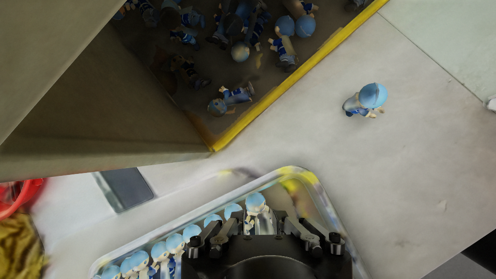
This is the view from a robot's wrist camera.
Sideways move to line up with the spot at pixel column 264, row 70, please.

1.1 cm to the right

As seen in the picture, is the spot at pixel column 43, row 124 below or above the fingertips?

Above

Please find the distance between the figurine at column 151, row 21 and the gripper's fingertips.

Roughly 29.7 cm

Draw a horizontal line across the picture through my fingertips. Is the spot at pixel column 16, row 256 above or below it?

Below

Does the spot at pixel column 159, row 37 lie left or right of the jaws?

Left

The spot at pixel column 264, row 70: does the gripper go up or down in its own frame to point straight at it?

Up

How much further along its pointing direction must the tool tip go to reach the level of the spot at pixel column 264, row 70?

Roughly 3.0 cm

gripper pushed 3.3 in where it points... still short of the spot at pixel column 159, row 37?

No

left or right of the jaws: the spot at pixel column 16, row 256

Left

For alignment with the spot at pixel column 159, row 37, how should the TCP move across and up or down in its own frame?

14.3 cm to the left and 23.5 cm up

